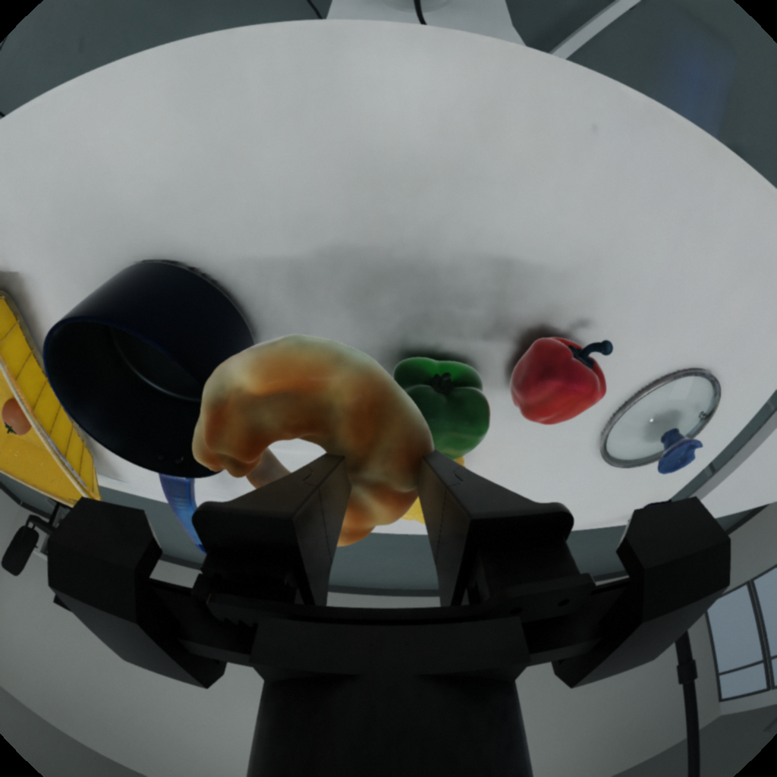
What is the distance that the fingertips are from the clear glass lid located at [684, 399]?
33.8 centimetres

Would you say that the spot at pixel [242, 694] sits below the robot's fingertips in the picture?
yes

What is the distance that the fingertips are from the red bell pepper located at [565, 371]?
13.8 centimetres

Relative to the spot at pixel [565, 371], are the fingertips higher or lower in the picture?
lower

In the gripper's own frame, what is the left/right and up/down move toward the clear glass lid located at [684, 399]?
30.9 centimetres right; 4.5 centimetres down

